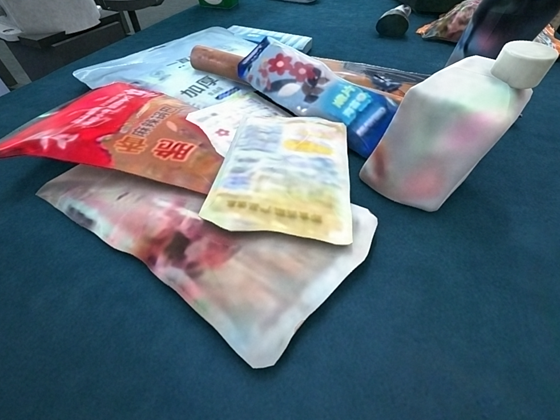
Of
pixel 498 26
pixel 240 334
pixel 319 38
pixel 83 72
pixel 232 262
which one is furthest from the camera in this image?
pixel 319 38

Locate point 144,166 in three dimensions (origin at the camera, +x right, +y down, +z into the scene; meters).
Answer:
(-0.102, -0.032, 0.203)

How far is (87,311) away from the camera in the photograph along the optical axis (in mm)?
155

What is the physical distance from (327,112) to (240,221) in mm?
145

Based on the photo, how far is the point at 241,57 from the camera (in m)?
0.305

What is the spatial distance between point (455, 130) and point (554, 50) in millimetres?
55

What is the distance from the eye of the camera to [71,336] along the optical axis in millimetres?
146

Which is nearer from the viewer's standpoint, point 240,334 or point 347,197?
point 240,334

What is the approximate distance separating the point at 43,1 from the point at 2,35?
0.090 meters

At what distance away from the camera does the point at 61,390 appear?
0.425 ft

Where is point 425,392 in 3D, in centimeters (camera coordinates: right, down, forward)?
(7.0, 8.8, 13.0)

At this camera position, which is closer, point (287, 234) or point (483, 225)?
point (287, 234)

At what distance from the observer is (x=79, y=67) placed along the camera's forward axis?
379 mm

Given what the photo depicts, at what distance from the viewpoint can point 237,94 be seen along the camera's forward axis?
0.312 m

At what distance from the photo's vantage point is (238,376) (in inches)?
5.27

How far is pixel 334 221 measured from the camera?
0.170m

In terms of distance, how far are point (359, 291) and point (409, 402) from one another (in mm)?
56

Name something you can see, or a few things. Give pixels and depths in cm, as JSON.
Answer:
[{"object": "white packet", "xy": [219, 132], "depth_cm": 23.8}, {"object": "blue snack packet", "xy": [305, 79], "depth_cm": 26.4}, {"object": "white bottle", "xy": [416, 155], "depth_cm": 18.4}]
